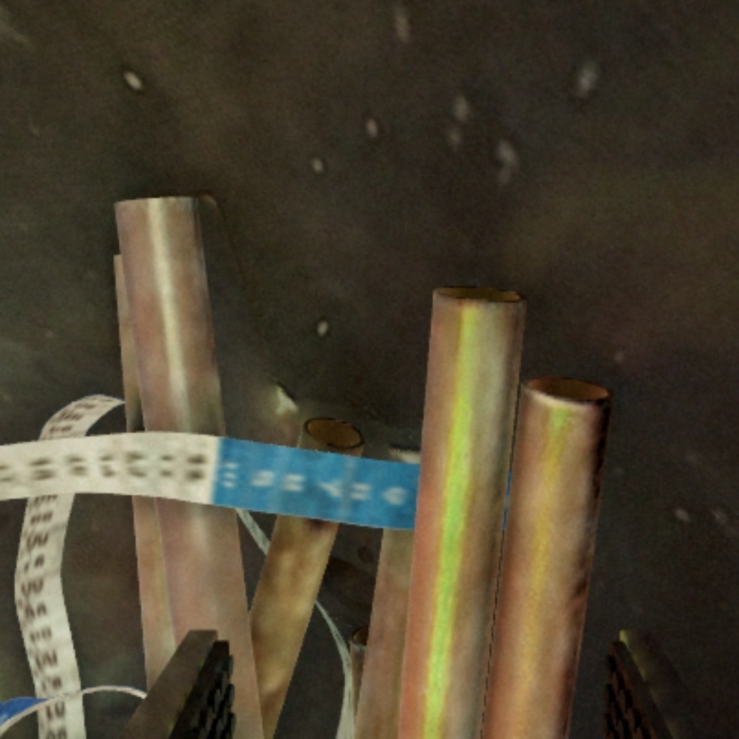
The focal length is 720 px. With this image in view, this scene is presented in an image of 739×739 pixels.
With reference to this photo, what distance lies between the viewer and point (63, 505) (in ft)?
0.919

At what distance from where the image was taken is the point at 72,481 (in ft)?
0.643

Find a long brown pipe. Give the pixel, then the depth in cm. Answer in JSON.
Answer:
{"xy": [516, 719], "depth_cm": 16.0}

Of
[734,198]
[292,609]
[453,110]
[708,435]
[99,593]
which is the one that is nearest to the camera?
[734,198]

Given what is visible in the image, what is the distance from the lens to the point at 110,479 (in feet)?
0.626

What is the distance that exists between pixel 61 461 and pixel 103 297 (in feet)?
0.207

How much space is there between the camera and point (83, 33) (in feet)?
0.467

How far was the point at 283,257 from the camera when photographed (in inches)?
7.88

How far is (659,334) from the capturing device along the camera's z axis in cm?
12.9

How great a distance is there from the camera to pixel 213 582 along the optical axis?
7.56 inches

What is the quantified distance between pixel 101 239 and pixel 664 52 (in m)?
0.183

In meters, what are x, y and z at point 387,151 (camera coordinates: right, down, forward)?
(0.004, -0.044, 0.141)

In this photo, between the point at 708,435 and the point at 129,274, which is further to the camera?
the point at 129,274

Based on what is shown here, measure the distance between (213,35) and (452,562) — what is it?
0.115 metres

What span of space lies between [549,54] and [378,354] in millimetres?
135

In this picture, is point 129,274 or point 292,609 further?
point 292,609

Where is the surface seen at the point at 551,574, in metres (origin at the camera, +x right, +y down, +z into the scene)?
(0.038, 0.042, 0.150)

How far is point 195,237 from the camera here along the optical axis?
7.14 inches
